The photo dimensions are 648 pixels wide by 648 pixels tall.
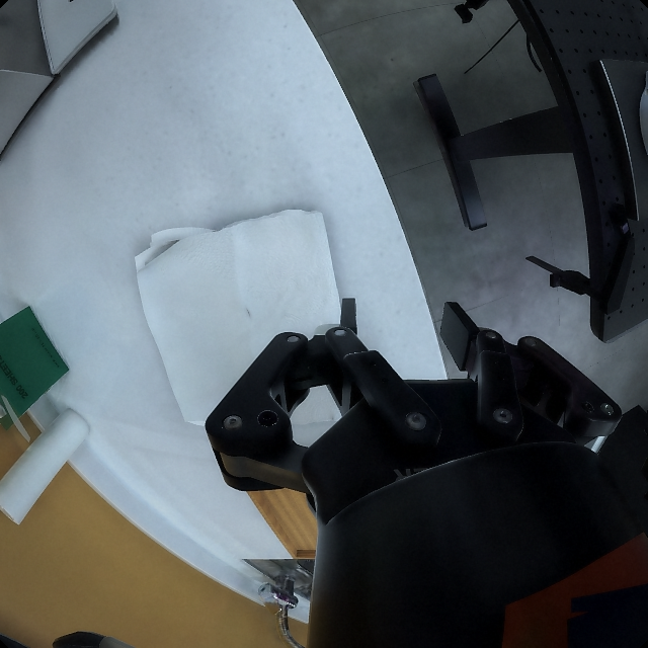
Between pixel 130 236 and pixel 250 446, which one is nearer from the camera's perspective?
pixel 250 446

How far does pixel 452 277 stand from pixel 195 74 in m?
1.100

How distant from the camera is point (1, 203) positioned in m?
0.241

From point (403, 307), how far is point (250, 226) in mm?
149

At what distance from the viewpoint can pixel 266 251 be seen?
0.820ft

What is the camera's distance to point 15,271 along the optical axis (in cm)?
28.5

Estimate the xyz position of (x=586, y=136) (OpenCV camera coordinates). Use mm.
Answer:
(326, -233, 238)

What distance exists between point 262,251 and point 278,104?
125 mm

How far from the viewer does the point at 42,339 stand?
1.030 ft

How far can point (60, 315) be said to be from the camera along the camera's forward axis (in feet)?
1.010

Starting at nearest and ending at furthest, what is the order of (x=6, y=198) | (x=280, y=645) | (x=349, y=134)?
(x=349, y=134) → (x=6, y=198) → (x=280, y=645)

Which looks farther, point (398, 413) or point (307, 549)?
point (307, 549)

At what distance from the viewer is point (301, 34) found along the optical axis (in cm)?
17.5

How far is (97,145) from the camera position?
0.218 meters

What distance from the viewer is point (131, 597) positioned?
0.350m

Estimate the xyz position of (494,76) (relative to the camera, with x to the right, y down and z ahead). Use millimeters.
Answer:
(619, -898, 757)

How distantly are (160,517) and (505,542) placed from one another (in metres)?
0.722
